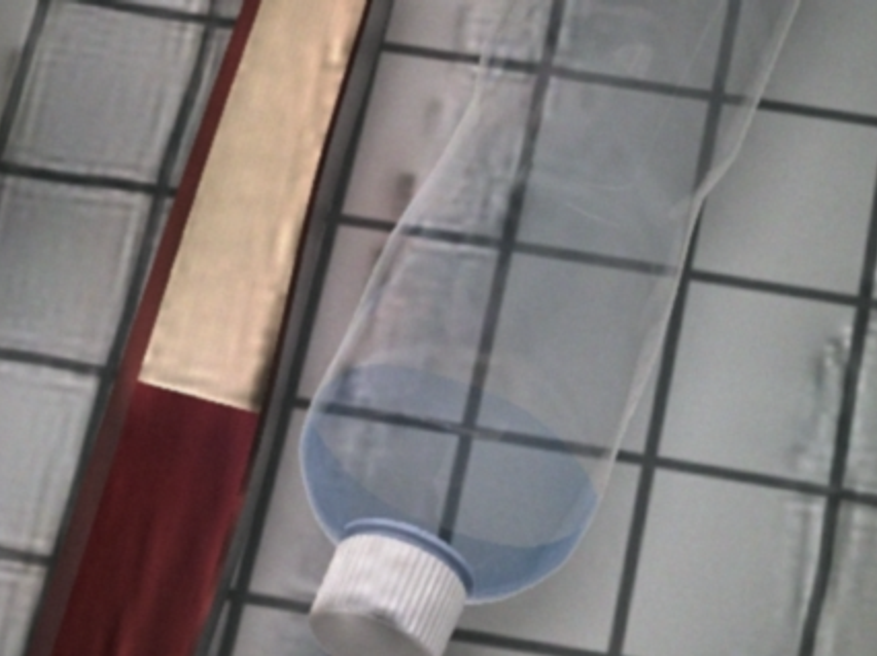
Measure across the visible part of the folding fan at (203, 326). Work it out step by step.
Real span: about 3.3 cm
Opposite edges: (138, 306), (292, 355)
Span in the image = sqrt((292 - 138)^2 + (355 - 306)^2) = 162 px
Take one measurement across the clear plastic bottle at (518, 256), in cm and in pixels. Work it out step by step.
Real span: about 5.7 cm
Opposite edges: (405, 211), (668, 316)
Span in the image = sqrt((668 - 405)^2 + (316 - 211)^2) = 283 px
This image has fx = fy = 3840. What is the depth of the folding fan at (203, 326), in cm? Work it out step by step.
Depth = focal length * real span / span in the image = 3840 * 3.3 / 162 = 78.2 cm
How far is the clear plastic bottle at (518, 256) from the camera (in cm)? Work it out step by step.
Depth = focal length * real span / span in the image = 3840 * 5.7 / 283 = 77.3 cm
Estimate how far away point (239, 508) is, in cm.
77.3
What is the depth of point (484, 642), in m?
0.77
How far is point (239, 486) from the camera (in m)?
0.78
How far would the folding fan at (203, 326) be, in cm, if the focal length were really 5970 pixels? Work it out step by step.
Depth = focal length * real span / span in the image = 5970 * 3.3 / 162 = 121.6 cm
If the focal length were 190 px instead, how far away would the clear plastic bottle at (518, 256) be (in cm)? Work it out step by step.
Depth = focal length * real span / span in the image = 190 * 5.7 / 283 = 3.8 cm
